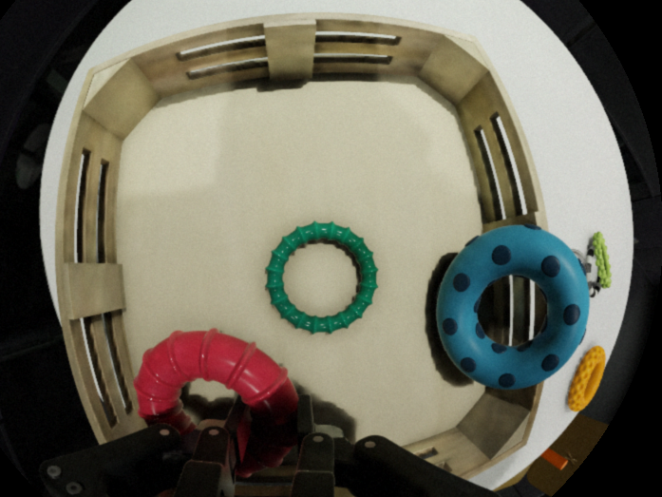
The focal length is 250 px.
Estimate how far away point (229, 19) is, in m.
0.170
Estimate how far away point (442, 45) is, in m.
0.118
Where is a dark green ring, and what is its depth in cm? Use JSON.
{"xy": [334, 324], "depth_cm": 12.9}
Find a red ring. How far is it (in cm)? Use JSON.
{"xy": [198, 361], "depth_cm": 9.8}
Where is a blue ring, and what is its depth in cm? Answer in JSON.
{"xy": [500, 247], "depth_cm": 9.5}
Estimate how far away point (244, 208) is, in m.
0.147
